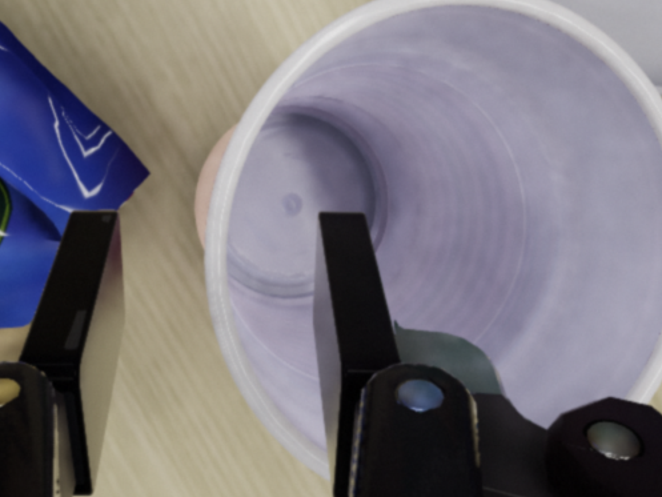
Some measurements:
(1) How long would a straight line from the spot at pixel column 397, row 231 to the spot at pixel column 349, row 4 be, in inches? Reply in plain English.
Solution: Roughly 2.8 inches.
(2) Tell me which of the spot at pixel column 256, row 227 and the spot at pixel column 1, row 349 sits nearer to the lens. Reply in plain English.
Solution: That's the spot at pixel column 1, row 349.
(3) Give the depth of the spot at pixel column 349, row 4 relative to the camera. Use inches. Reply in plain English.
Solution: Somewhere near 10.7 inches.
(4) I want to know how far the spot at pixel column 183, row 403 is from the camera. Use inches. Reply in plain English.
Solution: 10.6 inches from the camera.
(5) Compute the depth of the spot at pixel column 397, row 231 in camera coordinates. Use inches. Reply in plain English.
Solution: I'd estimate 10.6 inches.
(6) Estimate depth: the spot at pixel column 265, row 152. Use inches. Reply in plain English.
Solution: Looks like 10.5 inches.
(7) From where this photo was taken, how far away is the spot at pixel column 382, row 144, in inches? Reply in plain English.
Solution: Somewhere near 10.4 inches.
